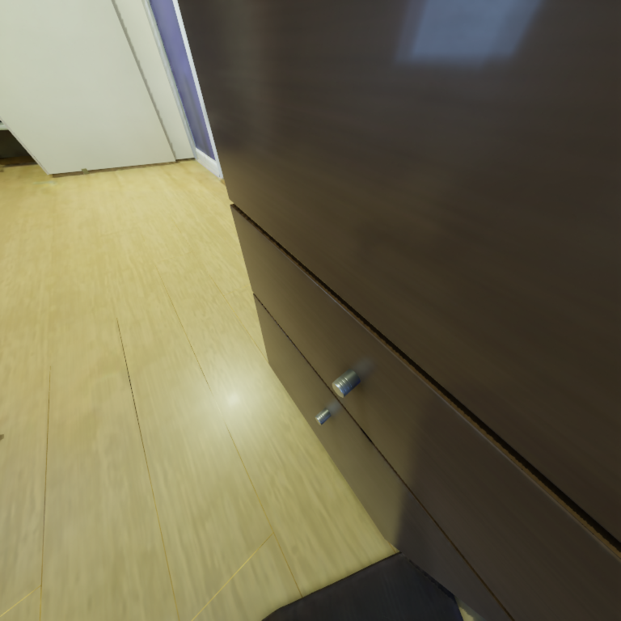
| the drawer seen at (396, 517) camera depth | 19.7 cm |
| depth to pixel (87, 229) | 80.5 cm |
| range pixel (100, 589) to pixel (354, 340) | 50.8 cm |
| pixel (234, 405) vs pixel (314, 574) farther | pixel (234, 405) |
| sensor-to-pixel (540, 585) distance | 8.0 cm |
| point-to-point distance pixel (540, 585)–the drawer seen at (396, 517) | 15.4 cm |
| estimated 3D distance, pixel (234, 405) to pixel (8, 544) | 34.1 cm |
